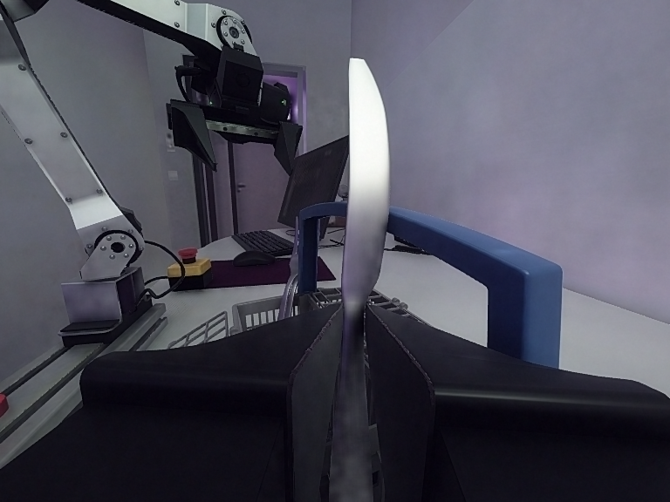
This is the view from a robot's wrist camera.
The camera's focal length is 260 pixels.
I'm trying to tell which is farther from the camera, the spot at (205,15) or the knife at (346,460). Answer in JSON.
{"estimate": "spot at (205,15)"}
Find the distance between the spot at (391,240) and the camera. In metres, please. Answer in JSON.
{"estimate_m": 1.247}
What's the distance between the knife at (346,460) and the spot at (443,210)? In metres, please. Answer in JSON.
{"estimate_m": 1.182}
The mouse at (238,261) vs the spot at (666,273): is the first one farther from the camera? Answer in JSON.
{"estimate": true}
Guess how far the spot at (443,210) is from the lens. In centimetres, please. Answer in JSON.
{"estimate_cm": 115.4}
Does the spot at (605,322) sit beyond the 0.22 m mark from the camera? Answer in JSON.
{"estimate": true}
